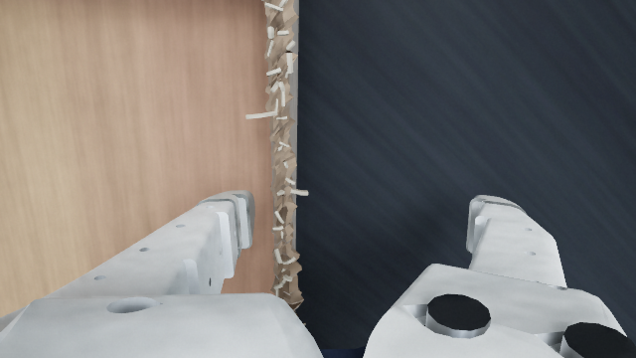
Let me know the depth of the point at (53, 209). Tell me briefly. -> Estimated at 5.6 inches.
Q: distance between the point at (53, 209) and the point at (37, 108)? Tell me briefly. -> 1.1 inches or so.
Camera-to-point at (571, 57) range? Tell me briefly. -> Close to 5.4 inches.
How much distance lies between the point at (387, 251) and the point at (571, 57), point to point? Tell me briefly. -> That's roughly 2.8 inches.
Depth reading at the point at (2, 115)? Tell me briefly. -> Maybe 5.2 inches.
Work out how far the point at (387, 251) is from the camera's viewpoint. Tell me briefly. -> It's about 6.3 inches away.
